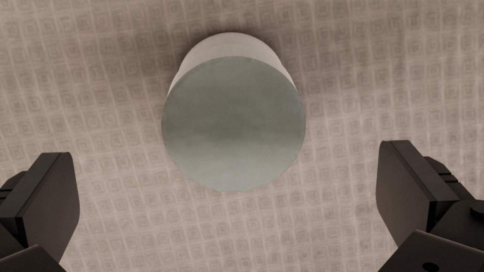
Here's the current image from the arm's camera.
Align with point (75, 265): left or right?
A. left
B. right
A

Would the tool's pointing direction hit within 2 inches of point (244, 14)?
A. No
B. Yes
B

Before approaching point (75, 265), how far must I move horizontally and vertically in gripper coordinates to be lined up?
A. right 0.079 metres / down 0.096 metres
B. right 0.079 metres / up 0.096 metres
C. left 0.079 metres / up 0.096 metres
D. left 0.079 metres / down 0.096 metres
D

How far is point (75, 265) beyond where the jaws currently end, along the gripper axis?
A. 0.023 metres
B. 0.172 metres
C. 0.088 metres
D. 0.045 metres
C

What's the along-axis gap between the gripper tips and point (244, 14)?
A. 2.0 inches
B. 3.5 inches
B

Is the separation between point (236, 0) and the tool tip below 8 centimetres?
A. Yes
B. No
B

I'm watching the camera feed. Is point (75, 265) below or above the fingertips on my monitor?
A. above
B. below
B

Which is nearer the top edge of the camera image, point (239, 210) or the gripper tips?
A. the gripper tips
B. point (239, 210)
A

